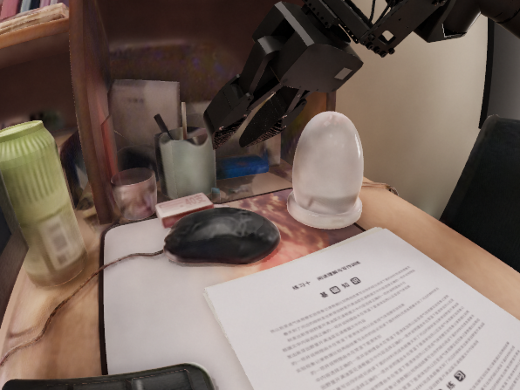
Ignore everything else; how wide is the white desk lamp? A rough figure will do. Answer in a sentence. A gripper closing on the white desk lamp needs an opening of about 3 inches.
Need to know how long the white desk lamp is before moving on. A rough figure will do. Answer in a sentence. The real-world length of the white desk lamp comes to approximately 5 inches.
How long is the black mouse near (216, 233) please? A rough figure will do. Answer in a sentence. From one end to the other, the black mouse near (216, 233) is roughly 5 inches.
